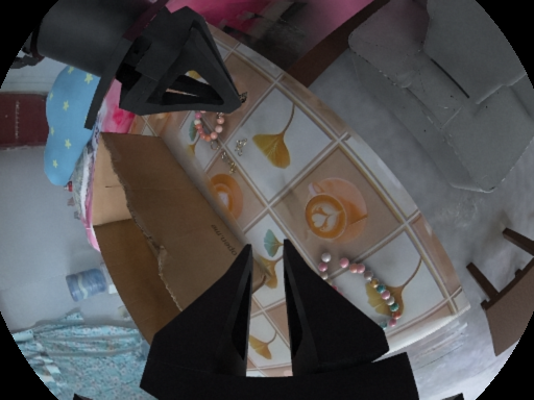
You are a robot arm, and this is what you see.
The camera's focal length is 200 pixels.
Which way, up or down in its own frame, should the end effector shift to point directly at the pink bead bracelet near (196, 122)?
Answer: In the end effector's frame, pointing straight at the pink bead bracelet near (196, 122) requires the gripper to move up.
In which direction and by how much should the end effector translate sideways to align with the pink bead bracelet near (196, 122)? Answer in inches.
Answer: My estimate is 4.0 in to the left.
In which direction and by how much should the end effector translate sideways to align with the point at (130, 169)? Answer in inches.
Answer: My estimate is 6.9 in to the left.
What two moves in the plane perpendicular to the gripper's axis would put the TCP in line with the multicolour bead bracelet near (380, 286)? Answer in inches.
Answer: It's 4.2 in to the right and 2.7 in down in the gripper's frame.
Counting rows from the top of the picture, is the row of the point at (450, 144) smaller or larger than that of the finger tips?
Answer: The row number is smaller for the point at (450, 144).
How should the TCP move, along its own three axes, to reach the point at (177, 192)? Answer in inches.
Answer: In the end effector's own frame, reaching the point at (177, 192) takes a move of 4.6 in to the left, 1.4 in down and 5.1 in forward.
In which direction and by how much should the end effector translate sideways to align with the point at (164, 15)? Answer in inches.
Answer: My estimate is 2.2 in to the left.
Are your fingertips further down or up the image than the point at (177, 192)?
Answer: The fingertips are further down in the image.
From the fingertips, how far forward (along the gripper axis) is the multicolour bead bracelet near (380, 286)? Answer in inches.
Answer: 0.3 in or so.
